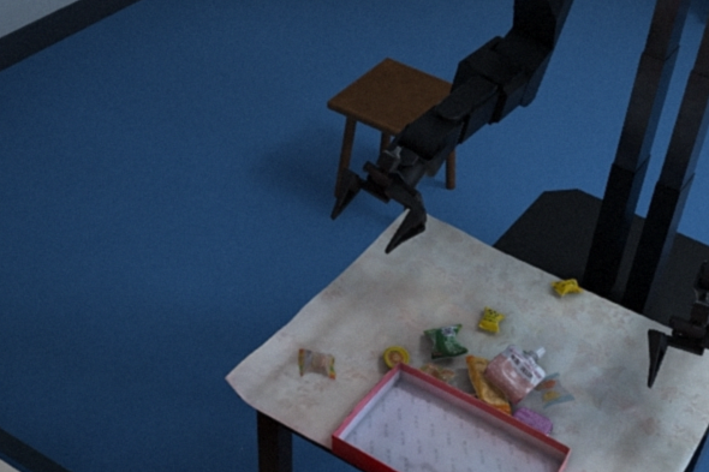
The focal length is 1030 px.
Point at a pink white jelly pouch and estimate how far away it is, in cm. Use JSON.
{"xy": [517, 376], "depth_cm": 151.0}
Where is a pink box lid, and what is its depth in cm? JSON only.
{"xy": [451, 441], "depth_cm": 145.5}
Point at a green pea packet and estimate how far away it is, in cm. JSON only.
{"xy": [442, 350], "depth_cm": 155.3}
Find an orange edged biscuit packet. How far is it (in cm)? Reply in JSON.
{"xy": [487, 394], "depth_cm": 149.4}
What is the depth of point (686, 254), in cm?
236.9
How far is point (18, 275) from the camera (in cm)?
242.4
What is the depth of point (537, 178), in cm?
293.6
